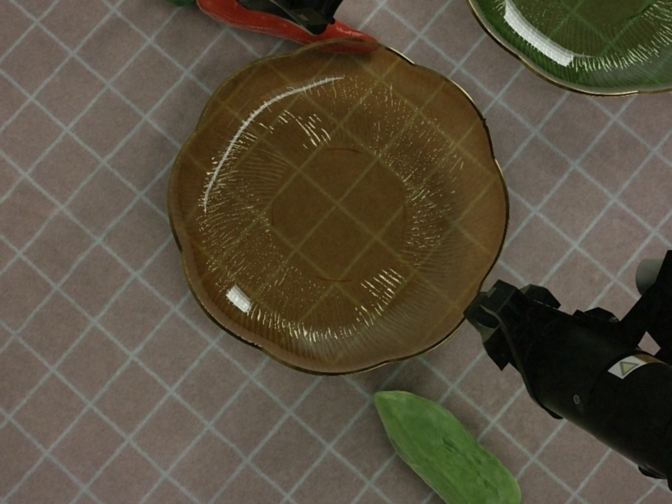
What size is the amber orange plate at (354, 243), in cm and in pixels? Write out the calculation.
Real span ≈ 24.4 cm
Edge pixels: (195, 128), (483, 285)
Span in the image = √((483 − 195)² + (285 − 128)²) = 328 px
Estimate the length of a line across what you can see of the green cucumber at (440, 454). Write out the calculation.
Real span ≈ 4.8 cm
Edge pixels: (420, 476), (466, 429)
Span in the image = √((466 − 420)² + (476 − 429)²) = 66 px
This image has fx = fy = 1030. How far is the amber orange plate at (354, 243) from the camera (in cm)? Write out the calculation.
Distance from the camera = focal length × real span ÷ span in the image = 1030 × 24.4 ÷ 328 = 76.6 cm
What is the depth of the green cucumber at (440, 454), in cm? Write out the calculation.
Distance from the camera = focal length × real span ÷ span in the image = 1030 × 4.8 ÷ 66 = 74.9 cm
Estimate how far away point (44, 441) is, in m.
0.77
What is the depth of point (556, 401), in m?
0.61
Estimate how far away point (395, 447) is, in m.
0.74
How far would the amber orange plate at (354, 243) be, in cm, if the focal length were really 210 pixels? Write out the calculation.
Distance from the camera = focal length × real span ÷ span in the image = 210 × 24.4 ÷ 328 = 15.6 cm
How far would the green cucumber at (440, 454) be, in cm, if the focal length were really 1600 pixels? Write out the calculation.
Distance from the camera = focal length × real span ÷ span in the image = 1600 × 4.8 ÷ 66 = 116.4 cm
